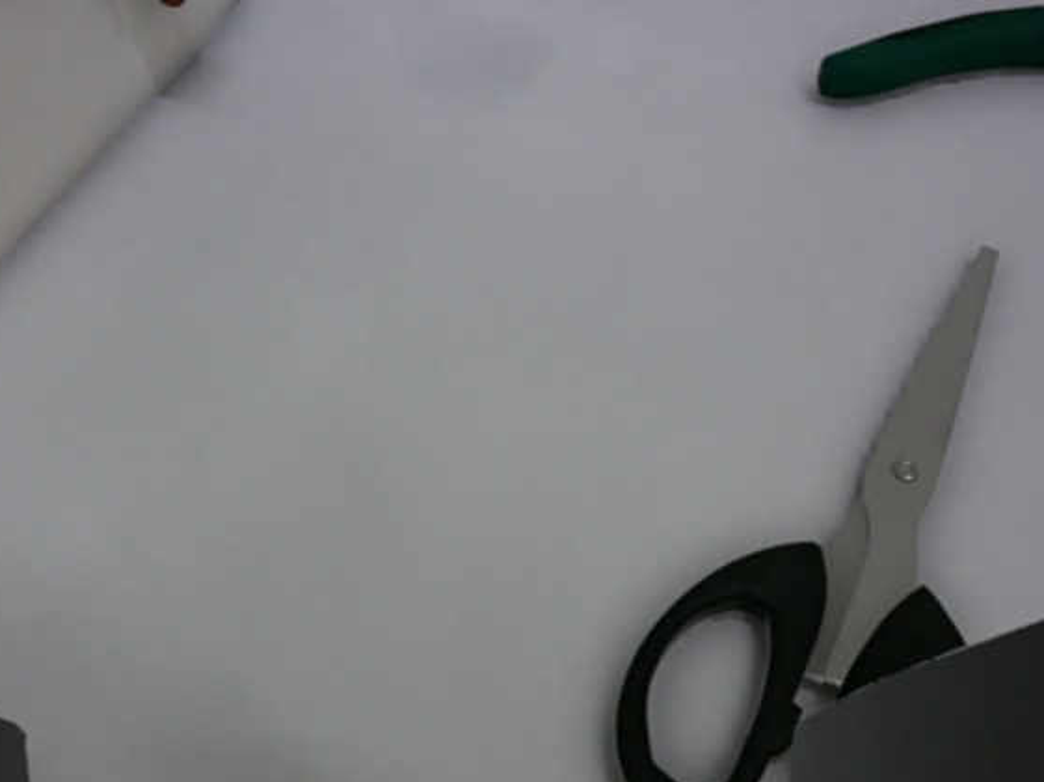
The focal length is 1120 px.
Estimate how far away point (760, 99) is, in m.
0.31
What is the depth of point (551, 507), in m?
0.24
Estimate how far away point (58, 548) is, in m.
0.24
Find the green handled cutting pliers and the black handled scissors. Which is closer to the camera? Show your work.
Green handled cutting pliers: at (909, 51), depth: about 29.6 cm
Black handled scissors: at (836, 611), depth: about 21.5 cm
Comparison: 21.5 < 29.6
Closer to the camera: black handled scissors
